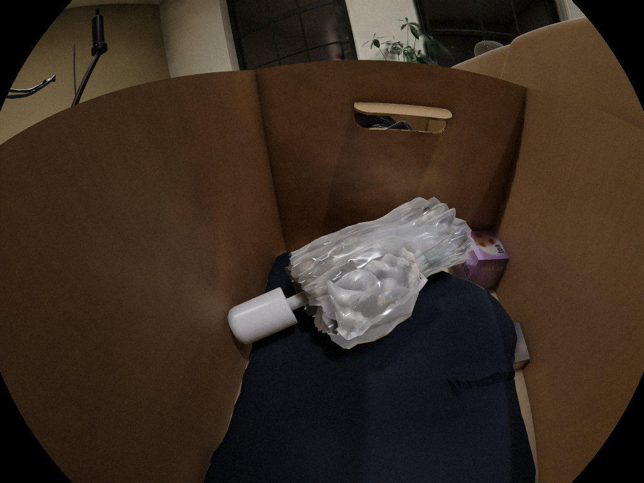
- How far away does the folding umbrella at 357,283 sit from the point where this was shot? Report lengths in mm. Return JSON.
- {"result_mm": 174}
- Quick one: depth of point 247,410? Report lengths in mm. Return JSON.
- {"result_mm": 157}
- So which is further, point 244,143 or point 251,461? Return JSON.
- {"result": "point 244,143"}
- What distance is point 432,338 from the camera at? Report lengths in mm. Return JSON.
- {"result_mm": 190}
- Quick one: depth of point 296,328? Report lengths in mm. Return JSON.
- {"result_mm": 218}
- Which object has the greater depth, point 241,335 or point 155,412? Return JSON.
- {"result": "point 241,335"}
